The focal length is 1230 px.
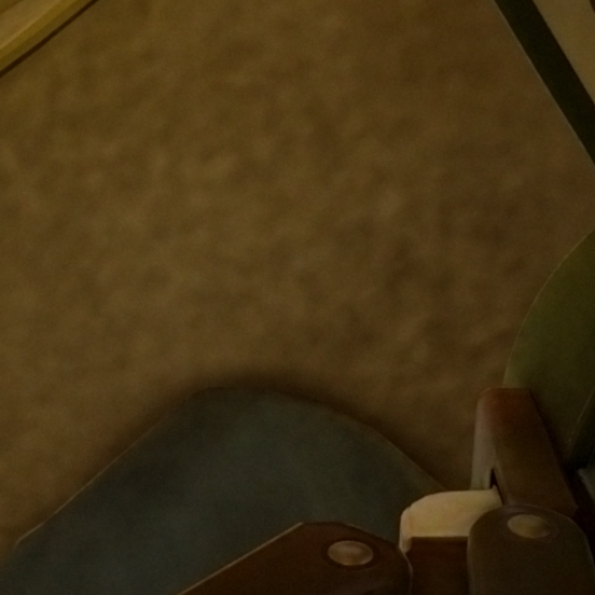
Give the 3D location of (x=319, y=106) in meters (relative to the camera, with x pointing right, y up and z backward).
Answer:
(0.005, 0.046, -0.300)

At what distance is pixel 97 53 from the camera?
30.2cm

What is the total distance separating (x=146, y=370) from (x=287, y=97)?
3.13 inches

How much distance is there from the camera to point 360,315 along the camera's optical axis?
0.315 m

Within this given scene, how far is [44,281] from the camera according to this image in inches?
12.50

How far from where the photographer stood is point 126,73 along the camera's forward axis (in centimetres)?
30.3

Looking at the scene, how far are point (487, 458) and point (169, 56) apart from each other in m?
0.176

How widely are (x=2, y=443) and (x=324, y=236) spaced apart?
0.105 m

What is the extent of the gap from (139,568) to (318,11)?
5.42 inches

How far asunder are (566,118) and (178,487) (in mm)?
178

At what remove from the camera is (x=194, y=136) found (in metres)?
0.304

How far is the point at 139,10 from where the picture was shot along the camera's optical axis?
0.984ft

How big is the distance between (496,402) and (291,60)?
0.160 m

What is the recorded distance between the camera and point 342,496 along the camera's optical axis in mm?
280

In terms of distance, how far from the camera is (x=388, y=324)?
31.6cm

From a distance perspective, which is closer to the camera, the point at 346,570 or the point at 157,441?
the point at 346,570

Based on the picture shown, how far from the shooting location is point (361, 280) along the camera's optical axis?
31.2 centimetres

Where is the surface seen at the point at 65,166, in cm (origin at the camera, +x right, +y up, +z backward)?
(-5.8, 3.3, -30.9)

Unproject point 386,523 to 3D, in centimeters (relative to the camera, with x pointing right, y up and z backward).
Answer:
(2.0, -5.2, -27.9)
